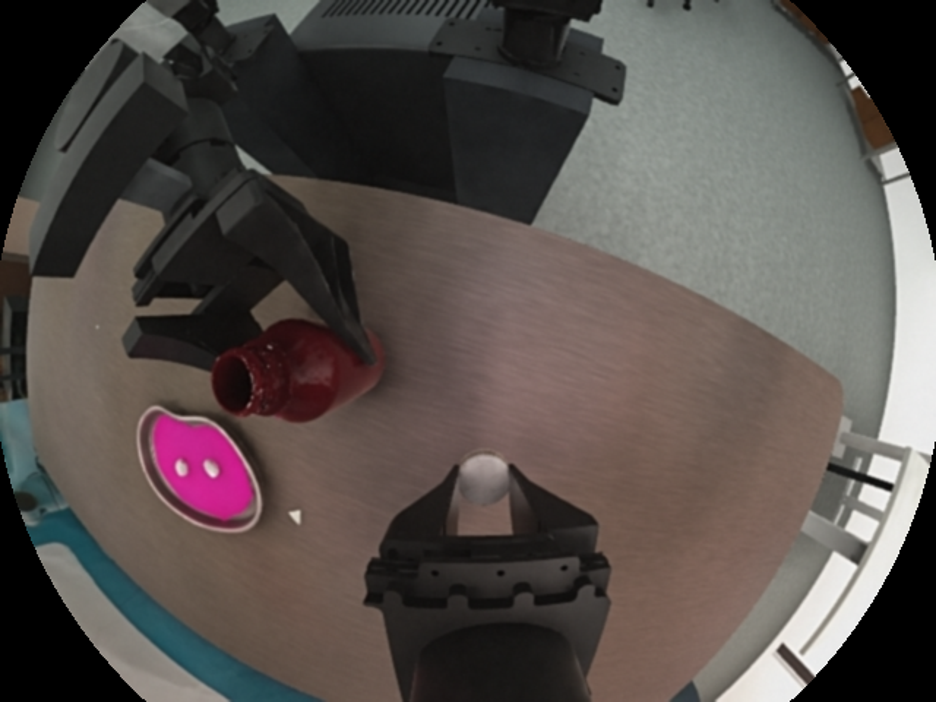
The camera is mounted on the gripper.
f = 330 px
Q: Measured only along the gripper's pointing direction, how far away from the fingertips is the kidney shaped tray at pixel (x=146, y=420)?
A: 0.053 meters
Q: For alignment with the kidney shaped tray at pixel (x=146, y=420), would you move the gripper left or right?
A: left
